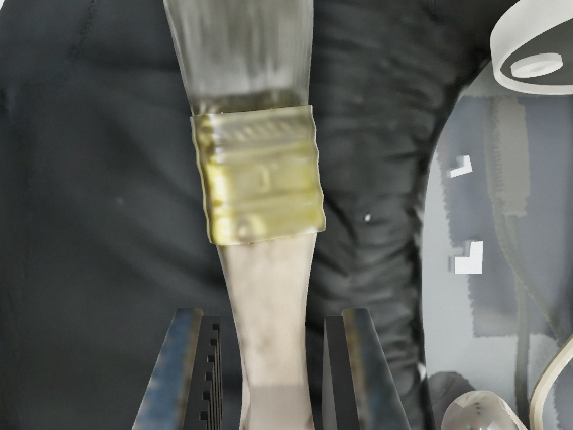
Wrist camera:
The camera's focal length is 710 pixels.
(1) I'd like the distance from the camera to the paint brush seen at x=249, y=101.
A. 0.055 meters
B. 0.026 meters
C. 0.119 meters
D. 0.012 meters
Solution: C.
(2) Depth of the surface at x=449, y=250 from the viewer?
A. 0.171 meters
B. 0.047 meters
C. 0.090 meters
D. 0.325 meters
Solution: A.
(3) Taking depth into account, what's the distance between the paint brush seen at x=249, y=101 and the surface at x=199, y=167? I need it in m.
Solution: 0.014 meters.
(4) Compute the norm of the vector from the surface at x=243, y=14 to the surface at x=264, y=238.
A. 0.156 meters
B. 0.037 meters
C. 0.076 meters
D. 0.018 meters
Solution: B.
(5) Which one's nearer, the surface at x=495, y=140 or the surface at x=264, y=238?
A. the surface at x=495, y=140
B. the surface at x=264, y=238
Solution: B.
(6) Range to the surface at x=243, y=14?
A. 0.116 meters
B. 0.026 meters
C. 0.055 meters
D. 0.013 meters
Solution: A.
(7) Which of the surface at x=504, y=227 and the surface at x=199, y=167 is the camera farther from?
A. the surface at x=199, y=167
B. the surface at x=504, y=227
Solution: B.
